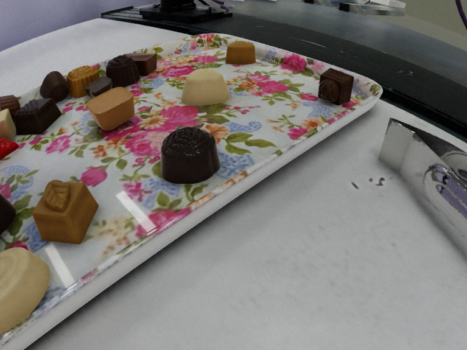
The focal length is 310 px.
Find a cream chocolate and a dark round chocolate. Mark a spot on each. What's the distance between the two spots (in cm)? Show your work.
Cream chocolate: at (7, 300), depth ≈ 7.1 cm
Dark round chocolate: at (183, 154), depth ≈ 12.5 cm
Gap in the image plane ≈ 7.3 cm
Depth gap = 12.5 - 7.1 = 5.4 cm
Straight-line distance = √(gap in the image plane² + depth gap²) = √(7.3² + 5.4²) = 9.1 cm
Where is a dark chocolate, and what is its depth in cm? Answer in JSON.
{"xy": [340, 94], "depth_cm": 19.8}
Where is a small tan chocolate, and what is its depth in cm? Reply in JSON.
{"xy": [75, 204], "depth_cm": 10.1}
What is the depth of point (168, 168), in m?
0.13
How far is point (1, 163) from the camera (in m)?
0.14
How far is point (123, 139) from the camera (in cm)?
15.7
